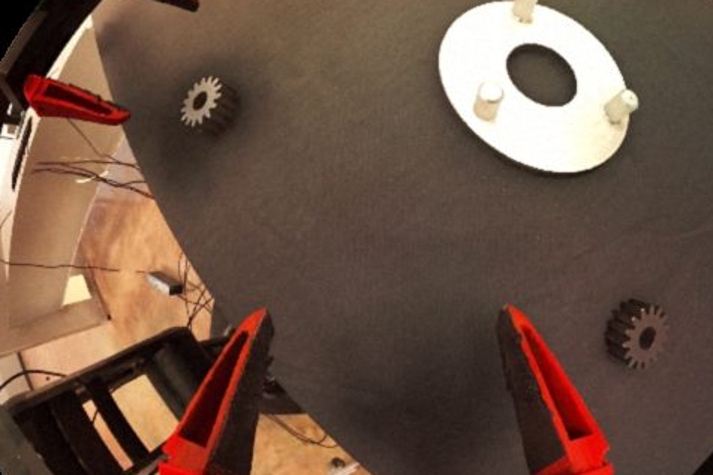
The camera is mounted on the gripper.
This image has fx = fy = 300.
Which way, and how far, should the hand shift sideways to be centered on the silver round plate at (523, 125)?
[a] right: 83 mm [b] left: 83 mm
a
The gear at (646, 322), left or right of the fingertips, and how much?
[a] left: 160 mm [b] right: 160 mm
b
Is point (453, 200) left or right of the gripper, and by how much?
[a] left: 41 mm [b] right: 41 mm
b
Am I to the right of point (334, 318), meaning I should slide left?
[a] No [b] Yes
b
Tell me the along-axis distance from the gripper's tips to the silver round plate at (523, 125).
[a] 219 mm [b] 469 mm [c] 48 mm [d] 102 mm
d
